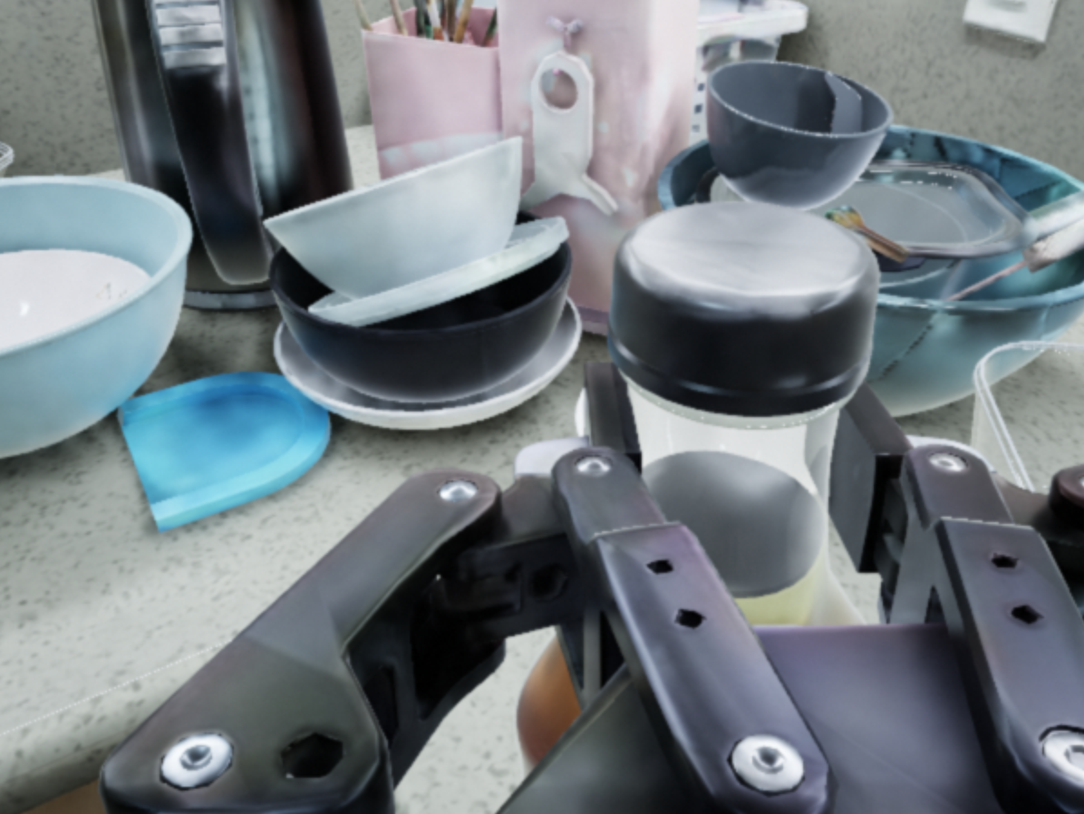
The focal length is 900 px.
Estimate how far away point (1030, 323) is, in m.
0.434
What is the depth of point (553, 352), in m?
0.548
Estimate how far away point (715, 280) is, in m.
0.127
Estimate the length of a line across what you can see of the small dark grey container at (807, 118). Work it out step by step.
Physical span: about 9.6 cm
Opposite edges: (707, 121), (877, 149)
Span in the image = sqrt((877 - 707)^2 + (149 - 121)^2) = 172 px
